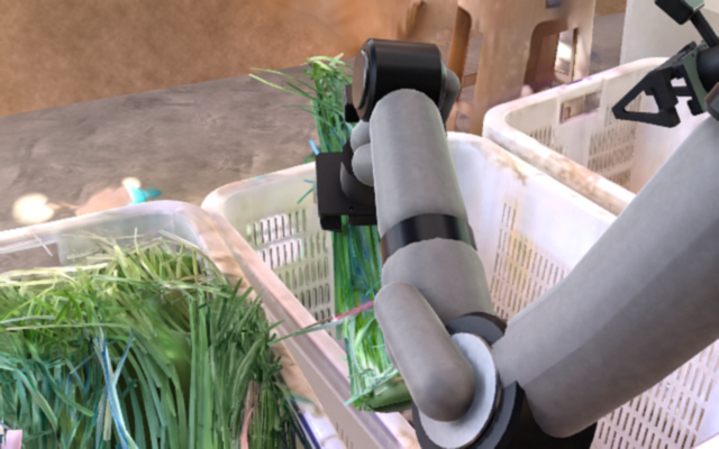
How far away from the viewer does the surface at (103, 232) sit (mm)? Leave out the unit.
1069

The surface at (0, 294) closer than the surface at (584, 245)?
yes

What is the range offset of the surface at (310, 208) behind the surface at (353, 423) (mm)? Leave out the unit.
333

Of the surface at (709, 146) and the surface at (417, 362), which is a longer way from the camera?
surface at (417, 362)

